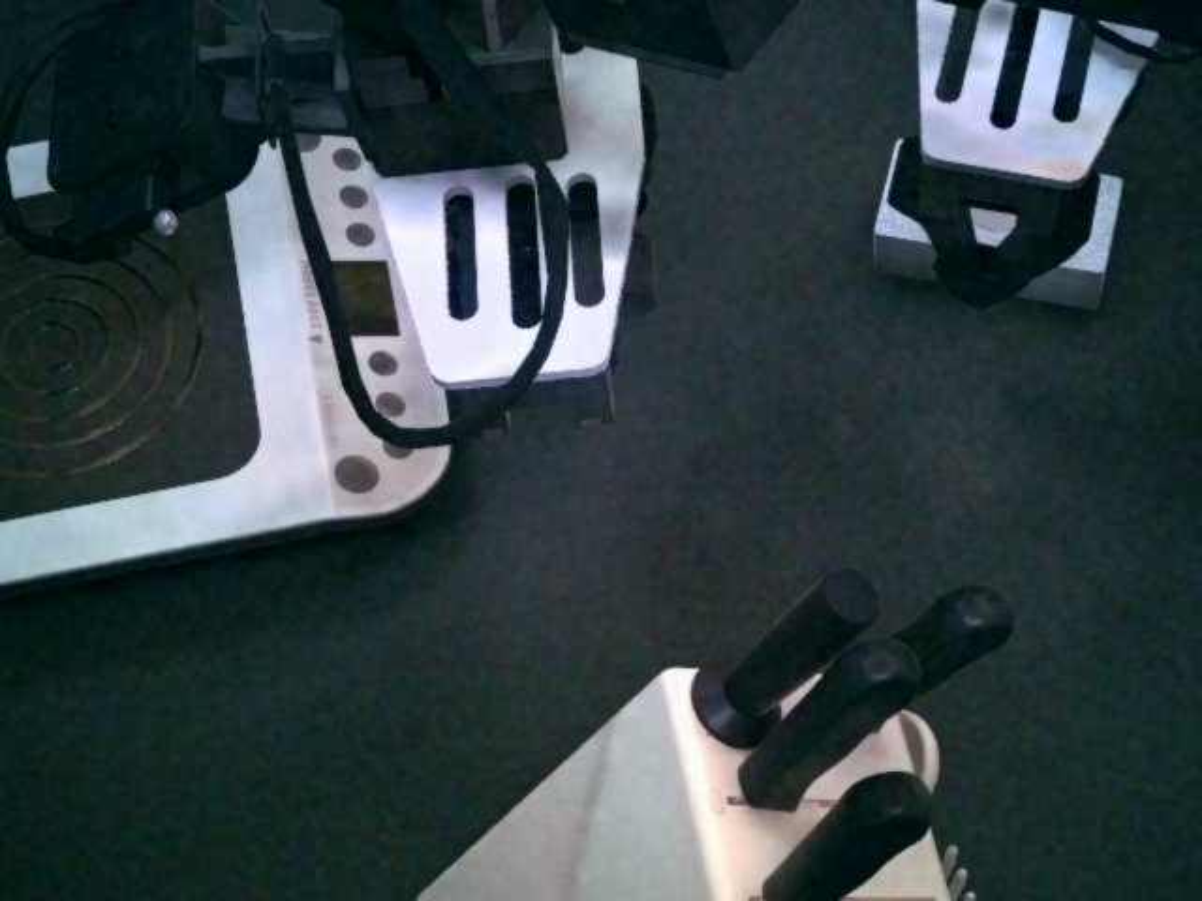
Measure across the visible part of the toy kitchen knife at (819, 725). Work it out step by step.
Actual span ≈ 1.7 cm
Edges: (796, 704), (850, 753)
Apparent span = √((850 - 796)² + (753 - 704)²) = 73 px
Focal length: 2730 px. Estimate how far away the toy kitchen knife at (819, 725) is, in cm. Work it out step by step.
Distance = focal length · actual span / apparent span = 2730 · 1.7 / 73 = 63.6 cm
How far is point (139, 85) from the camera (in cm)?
64.6
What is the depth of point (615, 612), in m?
0.791
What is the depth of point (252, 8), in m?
0.913
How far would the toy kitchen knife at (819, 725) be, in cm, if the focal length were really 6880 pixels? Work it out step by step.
Distance = focal length · actual span / apparent span = 6880 · 1.7 / 73 = 160.2 cm
